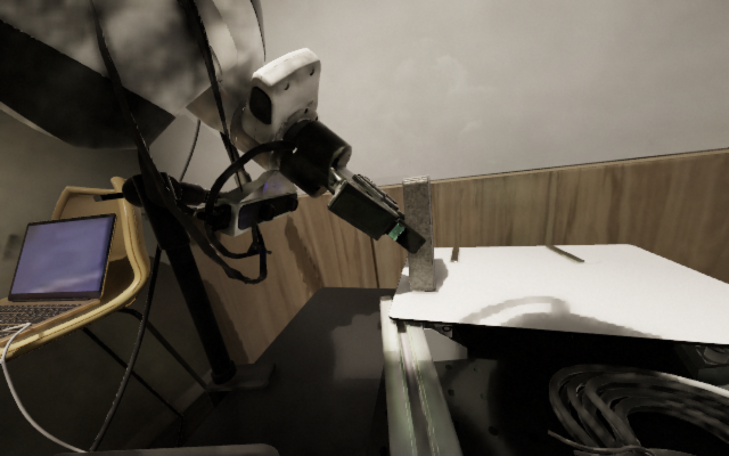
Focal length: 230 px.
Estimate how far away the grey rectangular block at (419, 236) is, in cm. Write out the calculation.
Real size ≈ 12.5 cm
Opposite edges: (415, 176), (423, 290)
Size in the image = √((423 - 415)² + (290 - 176)²) = 114 px
Depth = focal length · real size / size in the image = 230 · 12.5 / 114 = 25.2 cm
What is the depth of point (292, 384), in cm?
23.4
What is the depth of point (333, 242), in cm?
73.6
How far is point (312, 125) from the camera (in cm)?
23.2
